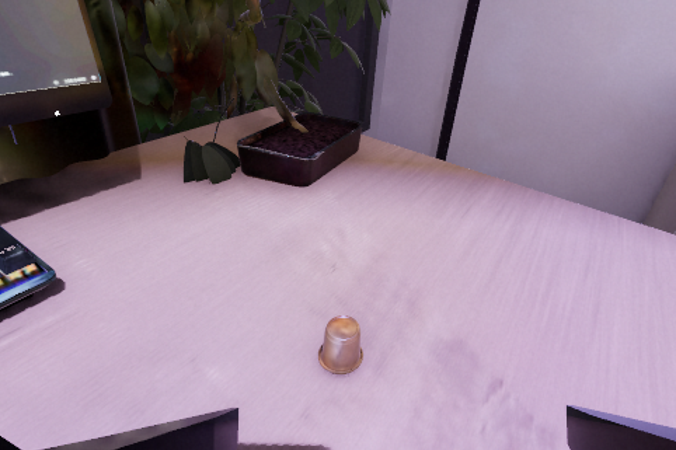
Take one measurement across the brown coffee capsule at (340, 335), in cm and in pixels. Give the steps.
Physical size ≈ 3.8 cm
Edges: (340, 315), (340, 373)
Size in the image = 373 - 315 = 58 px
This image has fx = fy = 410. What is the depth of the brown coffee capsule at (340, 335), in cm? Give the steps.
Depth = focal length × physical size / size in the image = 410 × 3.8 / 58 = 26.9 cm
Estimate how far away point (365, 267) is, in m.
0.365
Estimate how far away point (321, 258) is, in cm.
36.7
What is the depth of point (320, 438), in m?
0.230
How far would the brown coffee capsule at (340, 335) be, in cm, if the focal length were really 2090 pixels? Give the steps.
Depth = focal length × physical size / size in the image = 2090 × 3.8 / 58 = 136.9 cm
